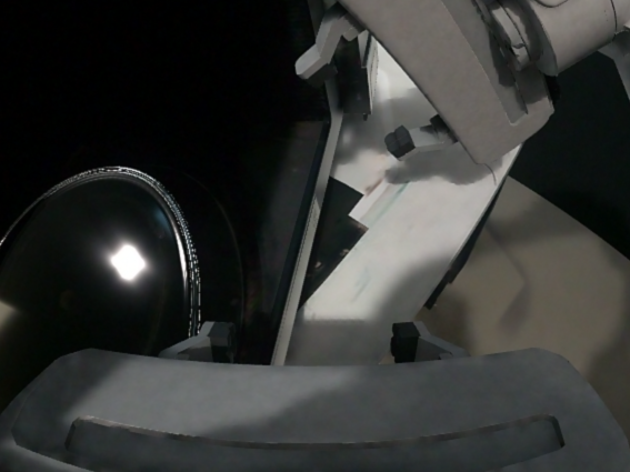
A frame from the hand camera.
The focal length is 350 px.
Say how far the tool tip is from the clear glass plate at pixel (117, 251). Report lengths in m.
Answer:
0.212
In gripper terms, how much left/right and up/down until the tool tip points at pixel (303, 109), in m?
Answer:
left: 0.007 and up: 0.125
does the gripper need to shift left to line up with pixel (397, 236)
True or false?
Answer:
False.
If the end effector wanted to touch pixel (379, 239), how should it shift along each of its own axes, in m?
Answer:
right: 0.059, up: 0.012 and forward: 0.140
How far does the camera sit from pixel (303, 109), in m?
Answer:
0.294
